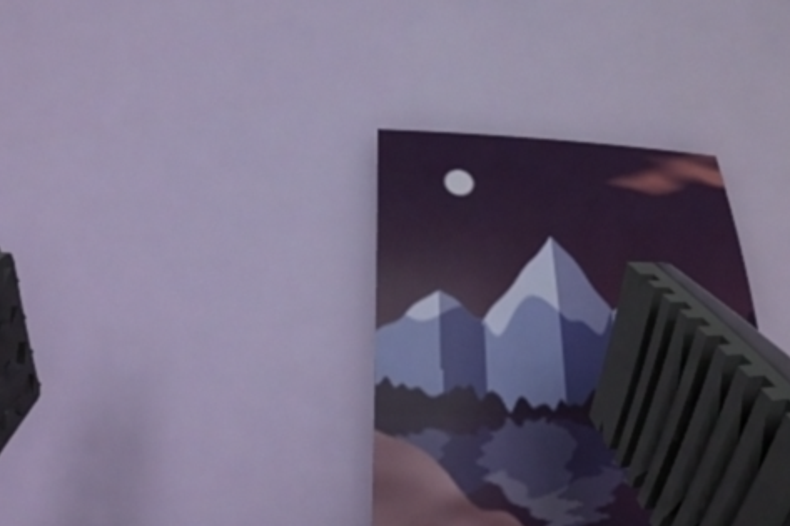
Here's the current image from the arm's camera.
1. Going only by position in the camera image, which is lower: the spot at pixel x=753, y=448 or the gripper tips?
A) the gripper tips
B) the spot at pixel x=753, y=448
B
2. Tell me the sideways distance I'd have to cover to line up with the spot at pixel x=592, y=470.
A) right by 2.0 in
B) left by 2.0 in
A
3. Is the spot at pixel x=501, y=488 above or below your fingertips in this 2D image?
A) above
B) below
B
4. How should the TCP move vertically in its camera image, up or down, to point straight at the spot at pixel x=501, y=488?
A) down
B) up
A
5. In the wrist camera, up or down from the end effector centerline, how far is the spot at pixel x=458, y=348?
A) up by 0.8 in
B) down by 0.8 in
B
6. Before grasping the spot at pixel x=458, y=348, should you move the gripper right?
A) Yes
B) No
A
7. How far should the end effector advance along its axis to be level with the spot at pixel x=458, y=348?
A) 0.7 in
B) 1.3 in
B
